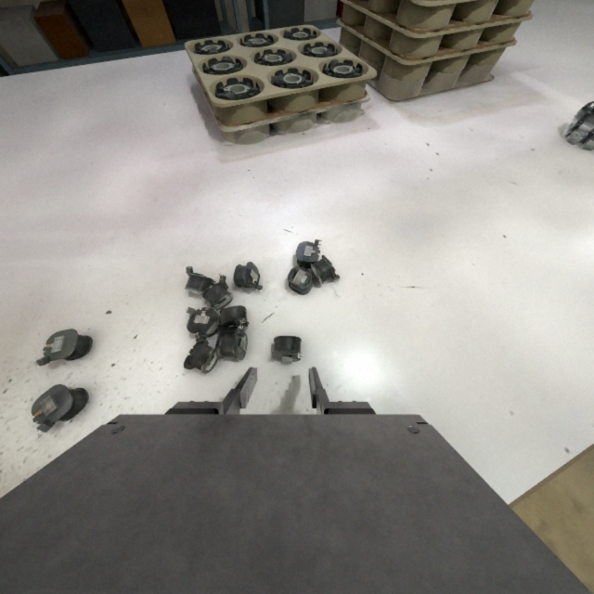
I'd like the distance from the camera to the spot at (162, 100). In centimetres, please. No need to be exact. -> It's roughly 50 centimetres from the lens.
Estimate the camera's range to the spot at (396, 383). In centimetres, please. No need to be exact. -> Maybe 22 centimetres.
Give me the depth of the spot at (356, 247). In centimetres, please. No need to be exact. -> Somewhere near 30 centimetres.
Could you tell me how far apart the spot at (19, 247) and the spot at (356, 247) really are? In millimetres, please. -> It's about 514 millimetres.
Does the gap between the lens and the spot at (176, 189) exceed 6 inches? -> Yes
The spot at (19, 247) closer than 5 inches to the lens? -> No
